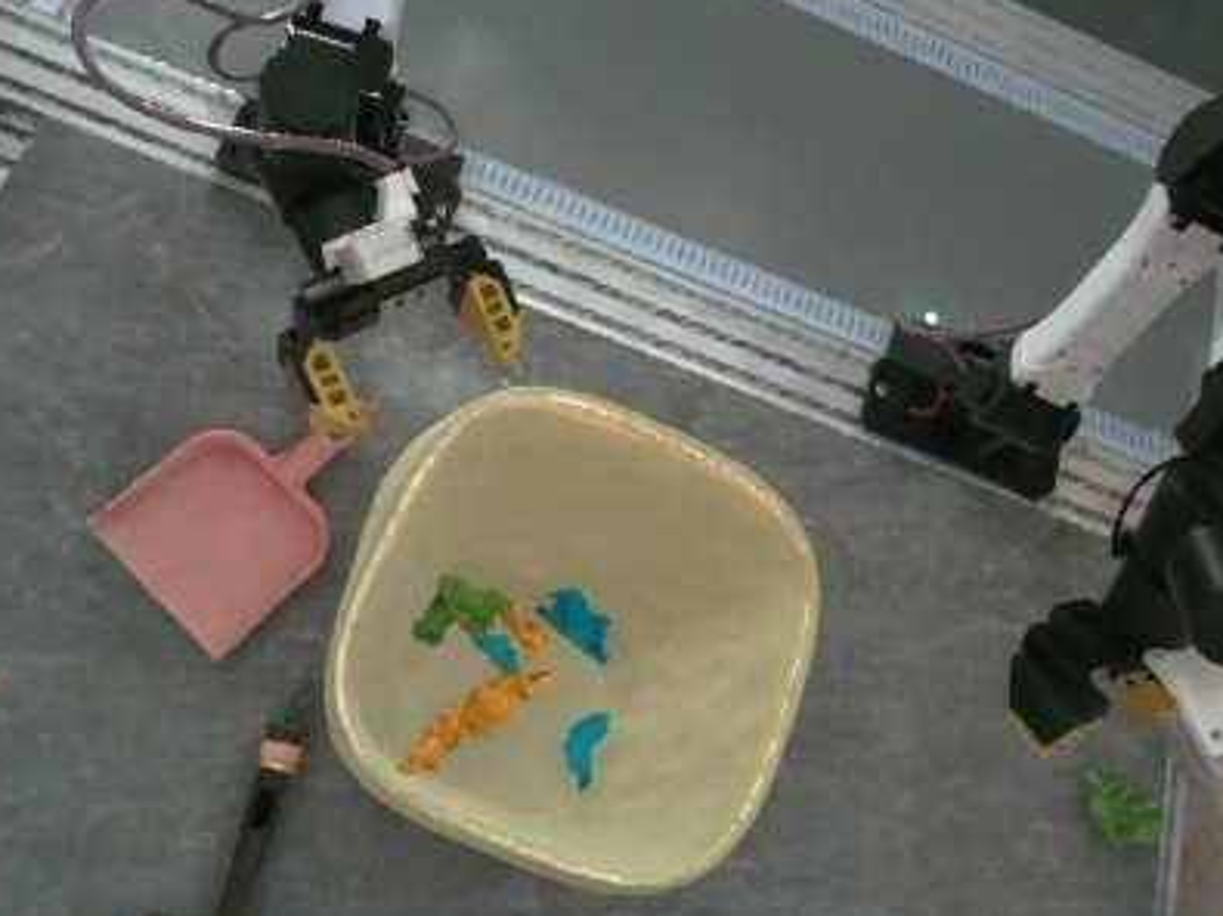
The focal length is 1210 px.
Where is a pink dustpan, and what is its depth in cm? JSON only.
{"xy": [236, 564], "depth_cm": 90.9}
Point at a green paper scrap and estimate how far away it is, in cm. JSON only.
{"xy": [1131, 815], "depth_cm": 102.1}
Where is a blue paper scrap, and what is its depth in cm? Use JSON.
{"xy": [586, 738], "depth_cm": 89.1}
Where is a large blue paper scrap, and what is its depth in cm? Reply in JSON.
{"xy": [574, 626], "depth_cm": 91.5}
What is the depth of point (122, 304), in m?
0.959
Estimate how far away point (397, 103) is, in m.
0.816
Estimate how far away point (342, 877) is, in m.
0.855
